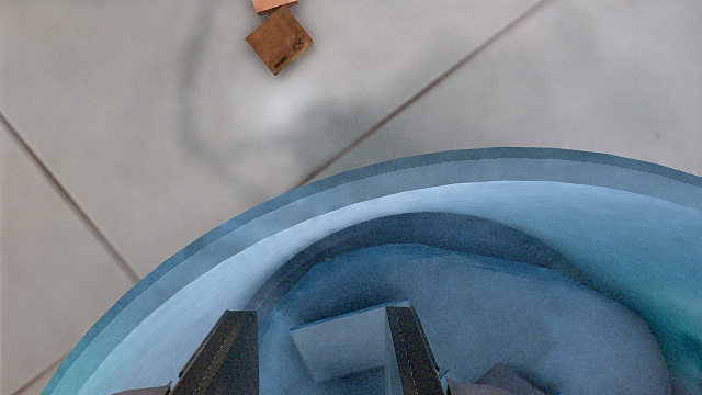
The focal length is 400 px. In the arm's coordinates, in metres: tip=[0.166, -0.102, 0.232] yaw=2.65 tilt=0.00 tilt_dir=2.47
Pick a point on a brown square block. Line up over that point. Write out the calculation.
Brown square block: at (283, 47)
Where the gripper would land: (338, 231)
Gap right in the picture ~ -0.030 m
Gap up in the picture ~ 0.100 m
Picture right, in the arm's axes = (cos(yaw), sin(yaw)) = (cos(2.65), sin(2.65)) = (-0.882, 0.472)
Picture up, in the arm's axes = (-sin(yaw), cos(yaw)) = (-0.472, -0.882)
Move = gap right * picture right + gap up * picture up = -0.030 * (-0.882, 0.472) + 0.100 * (-0.472, -0.882) = (-0.021, -0.102) m
Target = tip + move = (0.166, -0.102) + (-0.021, -0.102) = (0.145, -0.204) m
Length of the move = sqrt((-0.021)**2 + (-0.102)**2) = 0.104 m
Lined up before the move (within 0.02 m)? 0.104 >= 0.02, so no
